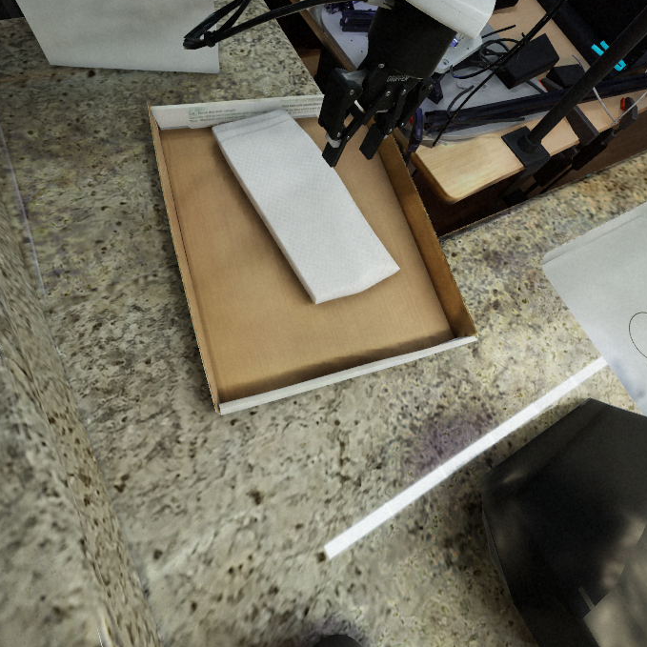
In terms of depth, which comes first from the camera: the white towel located at (292, 209) or the point at (230, 537)? Answer in a sentence.
=> Between the white towel located at (292, 209) and the point at (230, 537), the one more in the foreground is the point at (230, 537).
Measure how far the point at (344, 213) and the white towel located at (292, 209) are from each other. Answer in a sentence.
=> The 3D distance between the point at (344, 213) and the white towel located at (292, 209) comes to 69 millimeters.
Camera distance of the point at (433, 70)? Answer in a sentence.
=> The z-distance from the camera to the point at (433, 70) is 330 millimeters.
How far would I have to move to get from the point at (357, 398) to the point at (433, 70) in a straight line? Answer in a sentence.
=> Between the point at (357, 398) and the point at (433, 70), the distance is 352 millimeters.
which is nearer, the point at (580, 362) or the point at (357, 398)
Answer in a sentence.
=> Weighing the point at (580, 362) against the point at (357, 398) for camera distance, the nearer is the point at (357, 398).
How far into the scene is the point at (512, 296), counting from the camera? Answer in a sentence.
=> The camera sees the point at (512, 296) at a depth of 517 millimeters.
If I'm looking through this camera, how far away is the point at (344, 213)? Answer in a sentence.
=> In this image, the depth of the point at (344, 213) is roughly 454 millimeters.
How much distance separates the camera from the point at (336, 245)? Answer in a sentence.
=> The point at (336, 245) has a depth from the camera of 440 millimeters.
